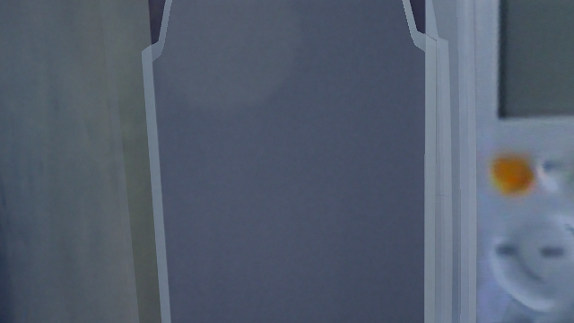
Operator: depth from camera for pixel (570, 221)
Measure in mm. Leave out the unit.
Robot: 148
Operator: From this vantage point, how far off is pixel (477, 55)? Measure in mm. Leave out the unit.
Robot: 143
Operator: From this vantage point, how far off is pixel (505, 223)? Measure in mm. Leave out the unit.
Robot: 150
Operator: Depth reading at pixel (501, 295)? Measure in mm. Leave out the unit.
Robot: 153
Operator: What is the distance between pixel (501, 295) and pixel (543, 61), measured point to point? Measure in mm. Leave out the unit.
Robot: 65
